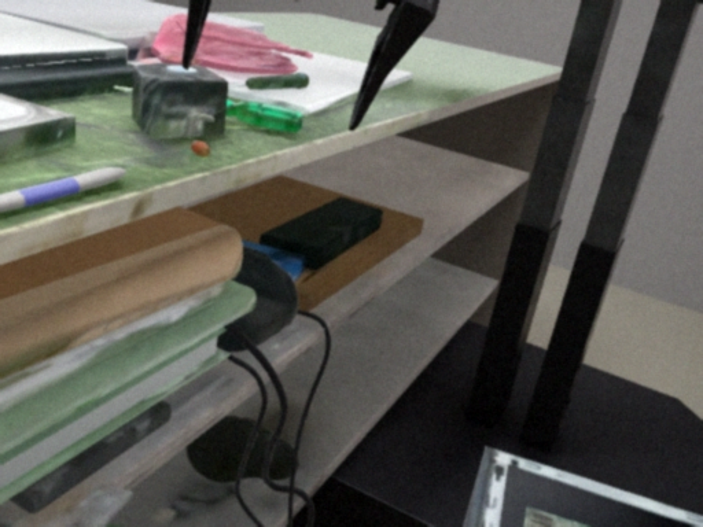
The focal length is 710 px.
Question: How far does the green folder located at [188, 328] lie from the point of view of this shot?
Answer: 555mm

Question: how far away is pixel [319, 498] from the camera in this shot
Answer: 1027mm

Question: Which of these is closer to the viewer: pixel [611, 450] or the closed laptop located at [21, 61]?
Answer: the closed laptop located at [21, 61]

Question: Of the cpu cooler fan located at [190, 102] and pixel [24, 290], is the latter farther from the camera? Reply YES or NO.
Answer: NO

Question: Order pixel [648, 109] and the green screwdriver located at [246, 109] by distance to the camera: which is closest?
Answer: the green screwdriver located at [246, 109]

